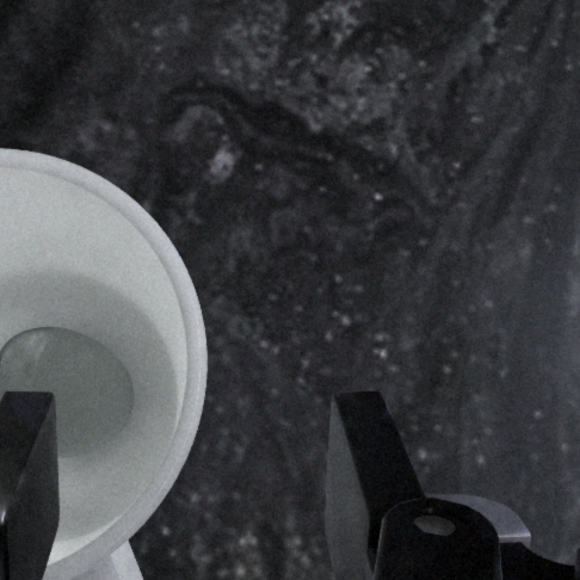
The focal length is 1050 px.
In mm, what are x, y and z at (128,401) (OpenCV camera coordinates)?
(-40, 28, 262)

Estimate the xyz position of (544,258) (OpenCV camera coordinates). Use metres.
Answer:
(0.068, -0.009, 0.288)

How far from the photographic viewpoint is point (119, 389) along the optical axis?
0.261 m

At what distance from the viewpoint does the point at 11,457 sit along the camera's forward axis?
0.128 metres

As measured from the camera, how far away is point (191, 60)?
0.292 m

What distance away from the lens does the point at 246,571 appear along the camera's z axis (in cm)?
26.6

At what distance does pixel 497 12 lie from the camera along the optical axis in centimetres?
30.2

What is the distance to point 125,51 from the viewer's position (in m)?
0.291

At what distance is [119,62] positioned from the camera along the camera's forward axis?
29.0 cm

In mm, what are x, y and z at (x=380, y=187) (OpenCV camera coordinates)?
(25, -28, 288)

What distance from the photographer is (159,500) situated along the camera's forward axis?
180 mm

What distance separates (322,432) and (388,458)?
0.144m

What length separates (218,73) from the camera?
29.2cm
